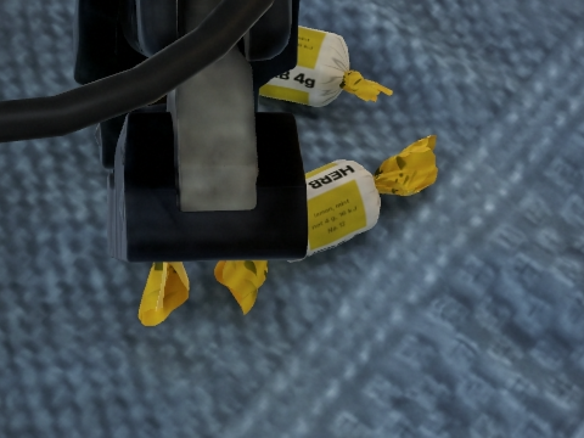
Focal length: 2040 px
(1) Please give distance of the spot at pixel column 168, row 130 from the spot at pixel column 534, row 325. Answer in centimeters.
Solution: It's about 14.4 cm.
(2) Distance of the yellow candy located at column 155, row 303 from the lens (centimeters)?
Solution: Estimated at 39.2 cm.
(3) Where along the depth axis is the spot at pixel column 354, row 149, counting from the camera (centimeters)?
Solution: 43.2 cm or so.
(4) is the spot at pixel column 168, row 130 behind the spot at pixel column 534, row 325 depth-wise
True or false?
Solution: false
